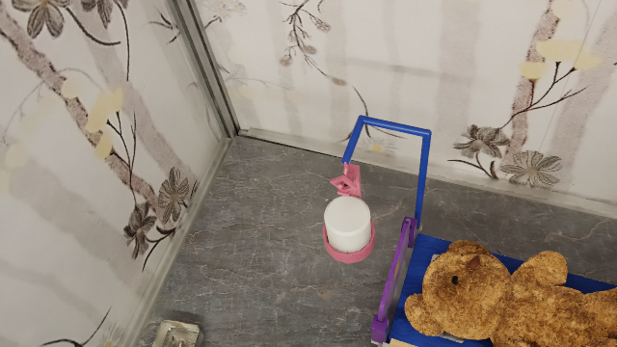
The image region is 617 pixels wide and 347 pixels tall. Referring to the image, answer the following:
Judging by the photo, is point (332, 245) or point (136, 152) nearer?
point (332, 245)

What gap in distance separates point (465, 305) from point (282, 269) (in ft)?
1.179

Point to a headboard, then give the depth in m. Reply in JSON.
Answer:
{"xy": [399, 257], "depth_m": 0.811}

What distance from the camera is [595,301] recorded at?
749mm

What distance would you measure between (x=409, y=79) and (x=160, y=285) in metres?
0.580

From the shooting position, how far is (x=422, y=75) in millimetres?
921

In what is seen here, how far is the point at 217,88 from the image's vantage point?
1.066 m

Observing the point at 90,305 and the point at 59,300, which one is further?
the point at 90,305

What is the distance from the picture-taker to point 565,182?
40.18 inches

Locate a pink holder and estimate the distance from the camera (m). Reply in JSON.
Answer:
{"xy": [353, 258], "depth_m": 0.822}

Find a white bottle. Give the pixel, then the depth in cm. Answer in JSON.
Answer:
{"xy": [338, 217], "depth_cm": 78.4}

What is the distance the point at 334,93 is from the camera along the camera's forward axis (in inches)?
40.44

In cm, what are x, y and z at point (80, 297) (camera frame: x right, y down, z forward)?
(-35.0, 19.0, 87.0)

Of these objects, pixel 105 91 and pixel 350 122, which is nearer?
pixel 105 91

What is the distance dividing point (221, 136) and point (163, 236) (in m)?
0.253

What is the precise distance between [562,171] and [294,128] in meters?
0.509

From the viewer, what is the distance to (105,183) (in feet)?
2.849

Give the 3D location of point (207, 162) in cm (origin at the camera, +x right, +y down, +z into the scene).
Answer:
(-20.8, -2.3, 117.1)

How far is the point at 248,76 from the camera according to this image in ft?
3.477

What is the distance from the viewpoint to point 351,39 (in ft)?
2.956
